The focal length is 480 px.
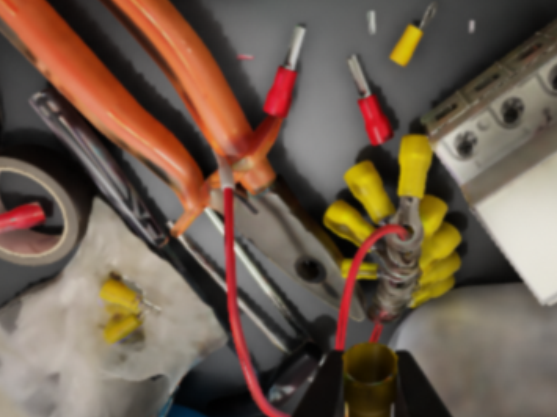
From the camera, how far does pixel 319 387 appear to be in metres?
0.086

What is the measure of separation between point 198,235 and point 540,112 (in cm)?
16.7

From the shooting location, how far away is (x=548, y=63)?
143 mm

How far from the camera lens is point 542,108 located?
149 mm

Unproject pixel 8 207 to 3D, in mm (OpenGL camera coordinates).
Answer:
(-126, 0, -259)

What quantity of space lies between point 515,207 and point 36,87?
0.668 feet

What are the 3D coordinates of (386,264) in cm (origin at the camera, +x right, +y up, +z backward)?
(4.6, -2.4, -20.1)

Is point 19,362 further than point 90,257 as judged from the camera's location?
Yes

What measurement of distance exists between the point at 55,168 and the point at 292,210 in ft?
0.342

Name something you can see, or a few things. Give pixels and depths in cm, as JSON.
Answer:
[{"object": "yellow ring terminal", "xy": [364, 364], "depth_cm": 10.3}, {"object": "plastic bag", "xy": [127, 303], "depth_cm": 24.3}, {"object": "orange pliers", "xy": [134, 7], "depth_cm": 18.8}, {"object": "thin red wire", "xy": [404, 256], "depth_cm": 19.7}, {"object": "tape roll", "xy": [55, 248], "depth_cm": 24.1}]

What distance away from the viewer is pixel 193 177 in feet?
0.715

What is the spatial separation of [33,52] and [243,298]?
0.142 metres

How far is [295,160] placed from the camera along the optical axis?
224 mm

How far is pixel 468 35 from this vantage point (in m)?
0.188

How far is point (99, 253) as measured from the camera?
0.248 metres

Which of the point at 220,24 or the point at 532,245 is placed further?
the point at 220,24

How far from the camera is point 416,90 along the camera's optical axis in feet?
0.660

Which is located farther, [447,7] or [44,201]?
[44,201]
